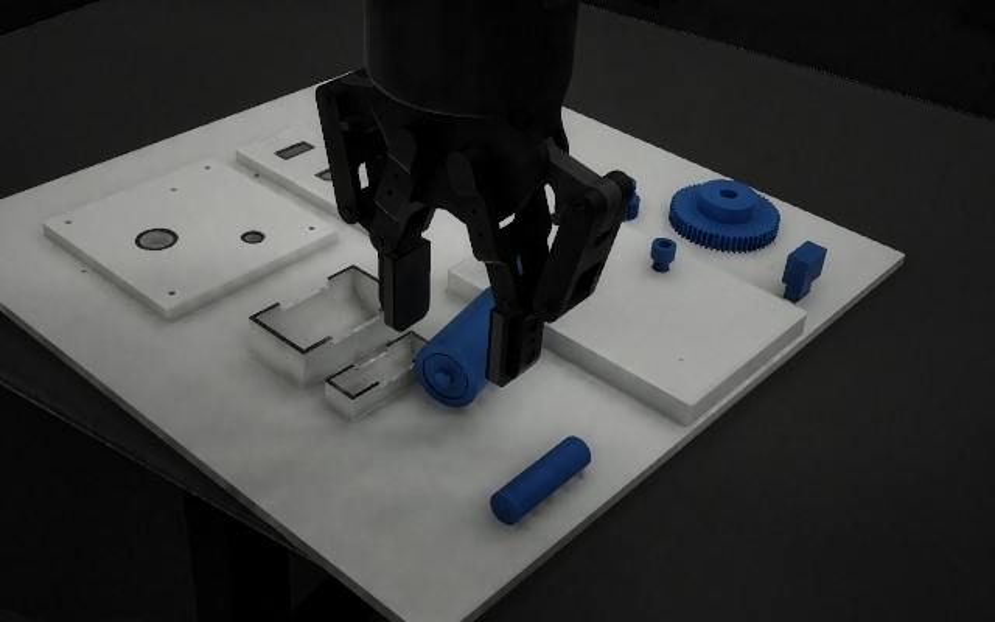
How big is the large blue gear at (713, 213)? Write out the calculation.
Physical size ≈ 6.2 cm
Endpoints: (670, 206), (778, 224)
Size in pixels = √((778 − 670)² + (224 − 206)²) = 109 px
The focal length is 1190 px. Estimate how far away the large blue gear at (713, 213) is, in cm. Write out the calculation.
Depth = focal length × physical size ÷ size in pixels = 1190 × 6.2 ÷ 109 = 67.7 cm
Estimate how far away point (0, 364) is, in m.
0.56
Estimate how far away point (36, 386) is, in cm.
54.5
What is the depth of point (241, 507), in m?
0.49
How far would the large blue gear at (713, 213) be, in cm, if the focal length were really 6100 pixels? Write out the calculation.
Depth = focal length × physical size ÷ size in pixels = 6100 × 6.2 ÷ 109 = 347.0 cm
